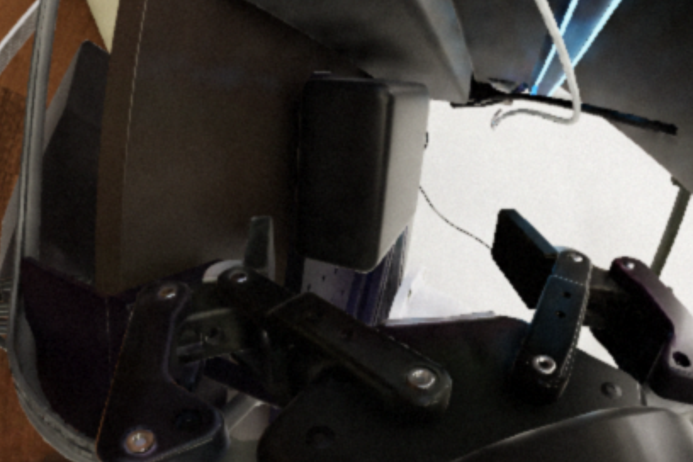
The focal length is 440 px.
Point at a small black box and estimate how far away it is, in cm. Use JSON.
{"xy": [367, 152], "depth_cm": 20.7}
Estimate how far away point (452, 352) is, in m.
0.087
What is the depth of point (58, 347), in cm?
15.8
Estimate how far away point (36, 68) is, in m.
0.179
